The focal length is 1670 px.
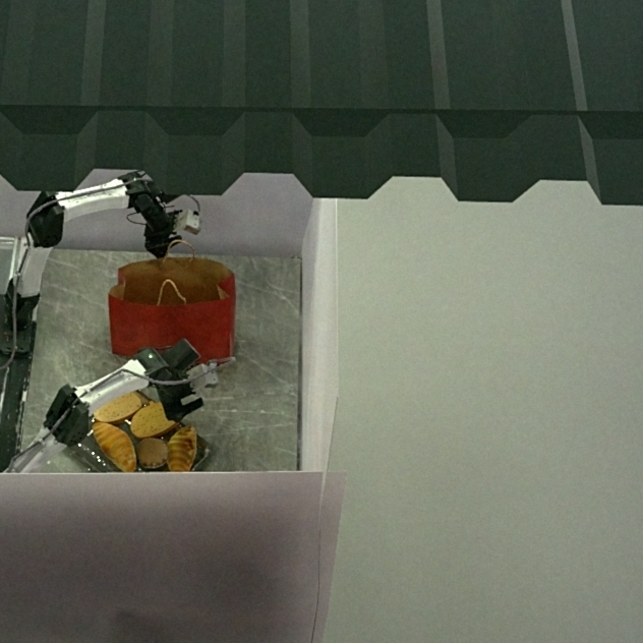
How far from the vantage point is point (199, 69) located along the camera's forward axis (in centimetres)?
239.9

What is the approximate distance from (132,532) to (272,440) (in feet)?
2.96

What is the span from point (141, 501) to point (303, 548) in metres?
0.39

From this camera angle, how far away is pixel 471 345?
545.2cm

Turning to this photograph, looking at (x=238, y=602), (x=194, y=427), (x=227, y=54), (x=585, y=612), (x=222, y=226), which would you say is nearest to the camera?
(x=227, y=54)

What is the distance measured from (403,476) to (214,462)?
1.03 m

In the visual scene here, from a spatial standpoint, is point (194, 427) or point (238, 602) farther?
point (194, 427)

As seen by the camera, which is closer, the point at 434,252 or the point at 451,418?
the point at 451,418

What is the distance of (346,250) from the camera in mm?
5639

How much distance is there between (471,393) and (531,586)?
690 mm

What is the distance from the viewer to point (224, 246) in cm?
470.6

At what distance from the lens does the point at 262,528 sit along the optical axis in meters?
3.47

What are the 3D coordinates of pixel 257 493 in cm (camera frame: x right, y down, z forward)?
(-12.8, 34.8, 336.2)

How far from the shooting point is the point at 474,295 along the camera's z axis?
18.267ft

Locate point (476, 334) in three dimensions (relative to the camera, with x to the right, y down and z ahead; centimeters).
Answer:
(51.0, 4.2, 547.9)

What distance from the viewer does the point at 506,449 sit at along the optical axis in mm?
5235

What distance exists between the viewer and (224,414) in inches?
171.76

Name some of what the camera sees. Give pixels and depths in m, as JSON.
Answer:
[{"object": "brown pastry", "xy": [158, 449], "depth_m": 4.225}, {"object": "orange striped croissant", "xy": [112, 434], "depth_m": 4.251}]
